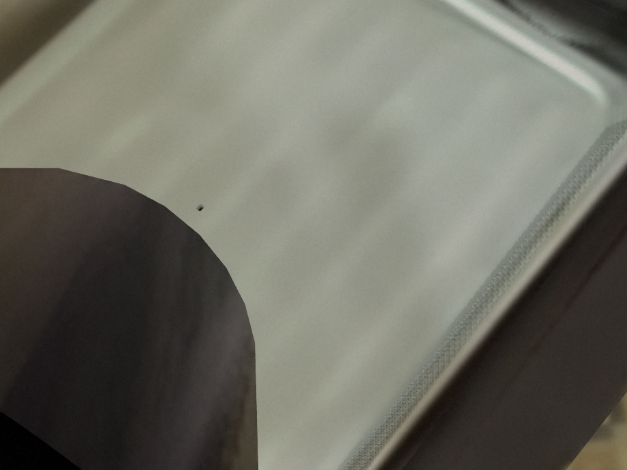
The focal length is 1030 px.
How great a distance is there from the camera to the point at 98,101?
291 mm

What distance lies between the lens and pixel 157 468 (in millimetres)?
19

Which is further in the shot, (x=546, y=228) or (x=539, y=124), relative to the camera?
(x=539, y=124)

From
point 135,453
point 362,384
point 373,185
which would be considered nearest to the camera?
point 135,453

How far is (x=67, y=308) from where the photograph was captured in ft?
0.07

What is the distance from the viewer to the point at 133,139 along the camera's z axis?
0.935 feet

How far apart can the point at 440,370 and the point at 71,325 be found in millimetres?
227

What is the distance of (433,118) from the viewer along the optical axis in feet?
0.93

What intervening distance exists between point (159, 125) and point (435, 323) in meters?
0.09

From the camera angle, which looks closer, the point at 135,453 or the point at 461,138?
the point at 135,453

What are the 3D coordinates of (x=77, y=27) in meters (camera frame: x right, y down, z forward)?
(-0.068, -0.060, 0.301)

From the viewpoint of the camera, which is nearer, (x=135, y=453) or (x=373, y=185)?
(x=135, y=453)

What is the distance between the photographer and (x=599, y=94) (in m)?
0.28

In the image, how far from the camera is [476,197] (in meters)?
0.27

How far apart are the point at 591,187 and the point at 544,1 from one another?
0.187 ft

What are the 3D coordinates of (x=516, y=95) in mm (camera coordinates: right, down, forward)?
(56, -39, 286)

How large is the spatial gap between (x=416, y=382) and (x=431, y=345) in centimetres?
1.2

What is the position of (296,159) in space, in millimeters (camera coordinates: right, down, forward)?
(-5, -21, 281)

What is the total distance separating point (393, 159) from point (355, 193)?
0.048 ft

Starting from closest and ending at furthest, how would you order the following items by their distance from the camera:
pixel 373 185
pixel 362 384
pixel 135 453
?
pixel 135 453 < pixel 362 384 < pixel 373 185

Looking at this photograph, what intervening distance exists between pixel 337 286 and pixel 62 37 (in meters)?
0.11

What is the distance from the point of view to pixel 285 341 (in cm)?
26.0

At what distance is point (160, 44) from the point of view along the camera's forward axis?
298 mm
